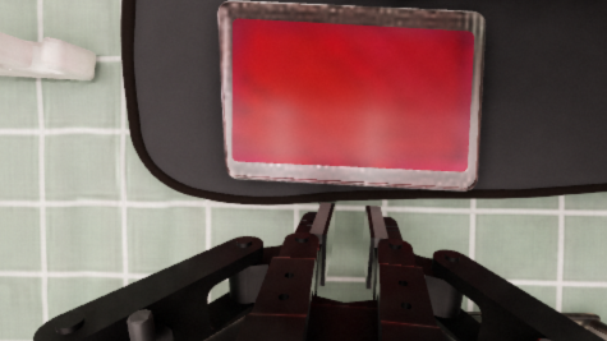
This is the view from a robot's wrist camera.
Operator: How far ahead of the fingertips is the wire stand @ (4, 58), measured along the gripper's pointing direction?
Robot: 18 mm
Operator: quick check: pixel (479, 197) left or right of the tool tip
Robot: right
Operator: How far forward, along the gripper's axis, is pixel (88, 160) from the tips of the jaws?
Robot: 28 mm
Operator: how far is the red ink pad case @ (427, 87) away from the gripper tips
Robot: 78 mm
Operator: wrist camera vertical offset from the tool axis to the wire stand @ (4, 58)
Robot: 76 mm up
Operator: in my own camera frame should I move up or down so I'm pointing straight at pixel (392, 81)
Robot: up
Operator: Going by the picture from the wrist, should the gripper shift up or shift down to point at pixel (88, 160)?
Robot: up
Operator: With 10 mm more along my pointing direction, would I still be short of pixel (392, 81)? Yes or no?
Robot: yes
